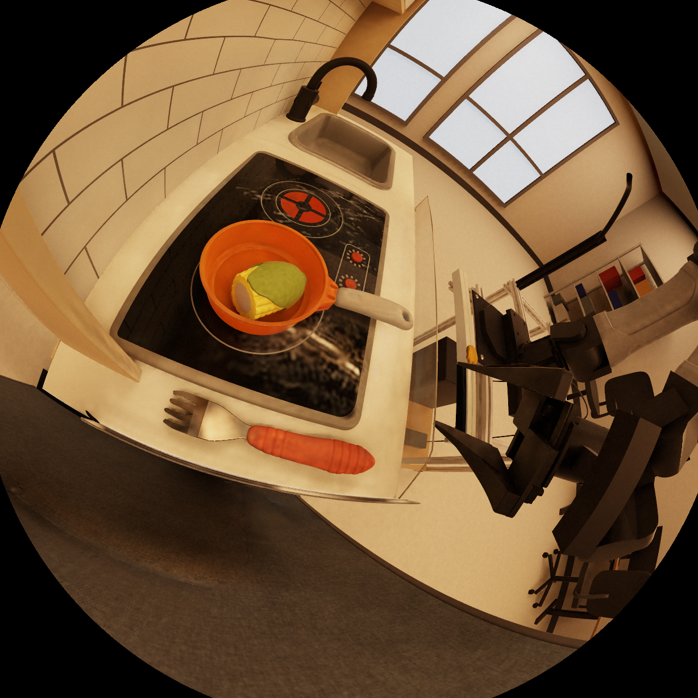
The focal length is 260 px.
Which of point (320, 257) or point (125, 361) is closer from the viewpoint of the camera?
point (125, 361)

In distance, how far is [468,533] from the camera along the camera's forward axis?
1.000 metres

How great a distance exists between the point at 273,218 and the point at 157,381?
168 mm

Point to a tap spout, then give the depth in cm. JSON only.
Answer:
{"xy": [366, 94], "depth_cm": 27.6}

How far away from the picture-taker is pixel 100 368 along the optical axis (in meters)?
0.110

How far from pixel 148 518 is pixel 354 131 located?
0.761 metres

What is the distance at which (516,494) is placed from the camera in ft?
0.436

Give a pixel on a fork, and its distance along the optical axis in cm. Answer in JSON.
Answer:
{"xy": [313, 448], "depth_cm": 15.3}

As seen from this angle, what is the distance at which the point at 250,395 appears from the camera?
0.502ft

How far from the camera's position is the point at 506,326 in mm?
388

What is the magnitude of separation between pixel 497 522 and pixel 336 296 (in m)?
1.699

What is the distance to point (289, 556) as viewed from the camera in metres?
0.275

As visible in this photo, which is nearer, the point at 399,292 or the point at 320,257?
the point at 320,257

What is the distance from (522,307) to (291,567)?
69.9cm

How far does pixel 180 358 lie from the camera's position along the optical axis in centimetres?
13.8

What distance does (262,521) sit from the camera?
1.288 feet

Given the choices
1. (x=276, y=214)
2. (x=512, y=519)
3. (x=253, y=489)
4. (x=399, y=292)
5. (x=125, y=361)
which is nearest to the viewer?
(x=125, y=361)

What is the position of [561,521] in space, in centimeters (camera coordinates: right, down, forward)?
(13.6, 11.1, 9.8)

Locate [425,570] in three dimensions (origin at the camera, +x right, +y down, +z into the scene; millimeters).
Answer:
(344, 1005, 826)
